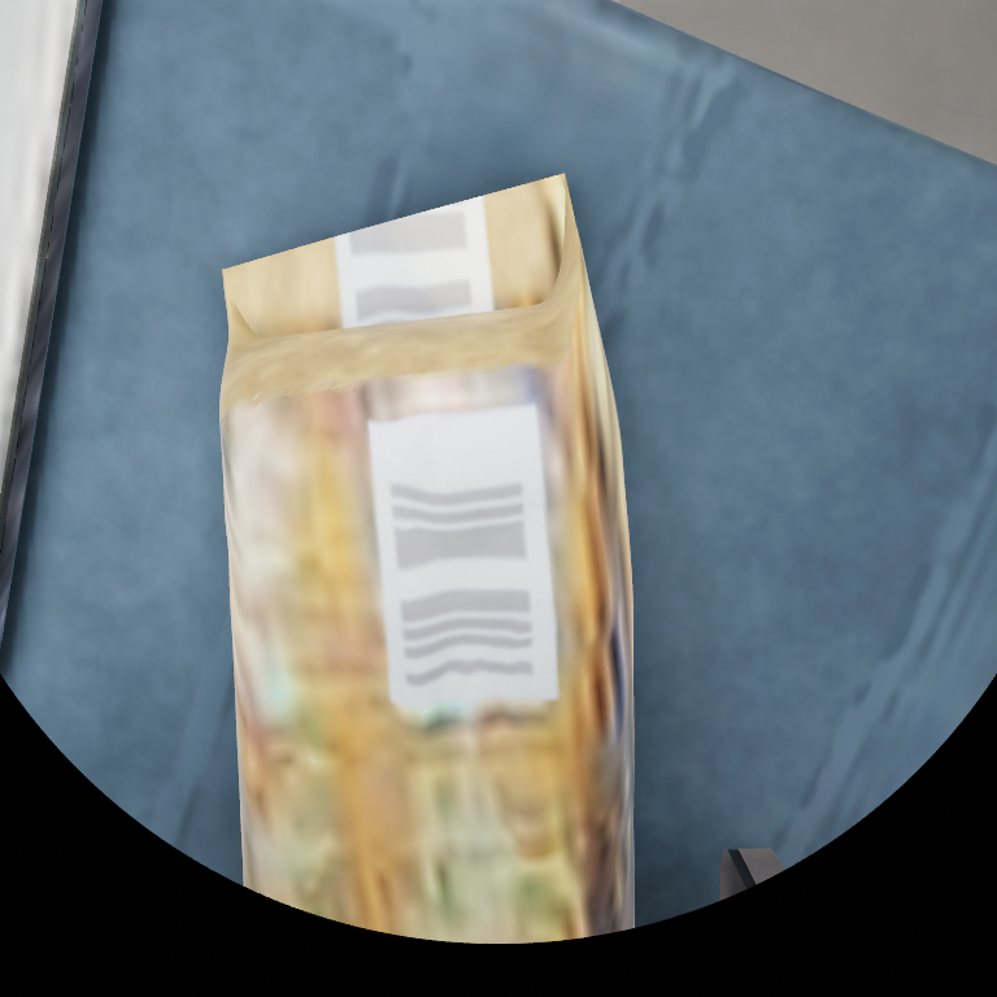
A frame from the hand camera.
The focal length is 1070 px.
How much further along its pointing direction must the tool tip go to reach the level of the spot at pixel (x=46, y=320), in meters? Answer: roughly 0.020 meters
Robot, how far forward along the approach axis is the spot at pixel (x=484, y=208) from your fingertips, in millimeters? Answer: roughly 21 millimeters
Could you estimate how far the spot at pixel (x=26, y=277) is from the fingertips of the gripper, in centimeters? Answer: roughly 11.6 centimeters
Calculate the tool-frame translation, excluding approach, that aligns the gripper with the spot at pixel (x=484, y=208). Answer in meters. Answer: right: 0.007 meters / up: 0.107 meters
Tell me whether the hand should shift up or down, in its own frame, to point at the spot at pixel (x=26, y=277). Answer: up
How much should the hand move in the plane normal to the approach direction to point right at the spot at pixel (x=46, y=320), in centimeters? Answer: left: 6.5 centimeters / up: 8.9 centimeters
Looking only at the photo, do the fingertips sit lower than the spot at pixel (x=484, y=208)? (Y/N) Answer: Y
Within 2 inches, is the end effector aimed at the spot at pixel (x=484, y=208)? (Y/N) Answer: N
